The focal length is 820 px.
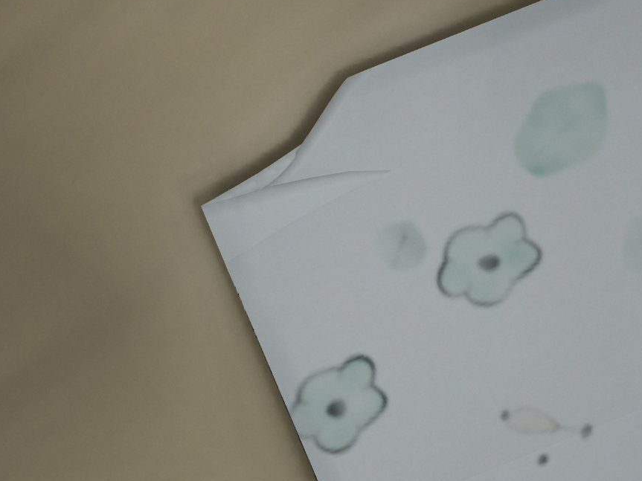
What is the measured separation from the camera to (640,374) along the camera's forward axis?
0.491ft

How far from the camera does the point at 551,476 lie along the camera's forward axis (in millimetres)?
152

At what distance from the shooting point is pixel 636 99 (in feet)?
0.469

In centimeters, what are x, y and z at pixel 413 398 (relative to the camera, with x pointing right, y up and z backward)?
(1.6, -2.8, -14.7)

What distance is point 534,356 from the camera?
147 millimetres

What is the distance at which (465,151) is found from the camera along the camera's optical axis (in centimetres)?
14.1

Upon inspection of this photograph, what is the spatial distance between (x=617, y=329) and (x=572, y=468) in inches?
1.07

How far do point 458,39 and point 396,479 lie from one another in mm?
78

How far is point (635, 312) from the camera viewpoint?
14.8 centimetres

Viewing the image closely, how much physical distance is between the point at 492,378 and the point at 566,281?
0.86 inches

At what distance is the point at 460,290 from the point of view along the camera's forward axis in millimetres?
145

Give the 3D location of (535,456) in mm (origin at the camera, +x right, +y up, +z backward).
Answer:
(39, -39, -151)

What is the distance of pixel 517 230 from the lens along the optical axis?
0.473 ft

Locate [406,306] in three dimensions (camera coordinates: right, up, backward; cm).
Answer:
(1.5, -1.2, -14.4)

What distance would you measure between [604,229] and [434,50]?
0.143ft

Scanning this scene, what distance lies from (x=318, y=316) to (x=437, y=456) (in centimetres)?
3.4

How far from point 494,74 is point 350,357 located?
5.5 centimetres

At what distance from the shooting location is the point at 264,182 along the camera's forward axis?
0.457 feet
